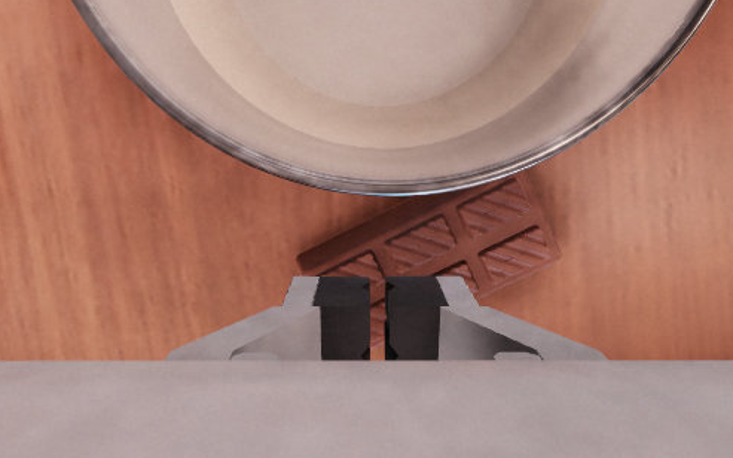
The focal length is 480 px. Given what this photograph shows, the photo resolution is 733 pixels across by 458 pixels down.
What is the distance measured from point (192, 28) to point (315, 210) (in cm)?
5.4

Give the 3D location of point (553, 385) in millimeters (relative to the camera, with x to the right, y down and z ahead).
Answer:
(15, 13, 38)

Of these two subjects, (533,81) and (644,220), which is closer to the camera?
(533,81)

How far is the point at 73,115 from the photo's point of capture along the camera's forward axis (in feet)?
0.426

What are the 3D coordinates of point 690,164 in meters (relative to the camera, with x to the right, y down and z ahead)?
(0.089, -0.018, 0.132)

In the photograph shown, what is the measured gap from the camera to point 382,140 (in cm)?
11.9

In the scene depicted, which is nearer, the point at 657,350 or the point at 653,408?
the point at 653,408

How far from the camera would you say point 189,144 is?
5.17 inches

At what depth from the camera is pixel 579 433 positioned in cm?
3.3

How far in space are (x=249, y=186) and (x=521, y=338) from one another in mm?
92

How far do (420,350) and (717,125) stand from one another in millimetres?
112

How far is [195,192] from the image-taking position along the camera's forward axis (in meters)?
0.134

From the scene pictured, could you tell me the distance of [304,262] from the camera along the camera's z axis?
13.0 cm

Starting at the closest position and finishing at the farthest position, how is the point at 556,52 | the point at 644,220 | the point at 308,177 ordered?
the point at 308,177, the point at 556,52, the point at 644,220

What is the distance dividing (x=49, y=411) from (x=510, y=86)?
0.376 feet

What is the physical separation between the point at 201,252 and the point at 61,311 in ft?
0.151

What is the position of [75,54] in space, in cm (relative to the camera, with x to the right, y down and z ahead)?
(-7.8, -4.7, 12.7)

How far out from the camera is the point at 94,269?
13.8 cm

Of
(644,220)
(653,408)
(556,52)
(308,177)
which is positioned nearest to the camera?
(653,408)

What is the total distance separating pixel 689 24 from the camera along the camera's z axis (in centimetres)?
7.9

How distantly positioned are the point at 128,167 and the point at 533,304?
0.121 meters

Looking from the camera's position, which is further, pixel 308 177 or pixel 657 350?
pixel 657 350

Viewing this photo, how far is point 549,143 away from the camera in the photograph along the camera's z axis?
0.082m
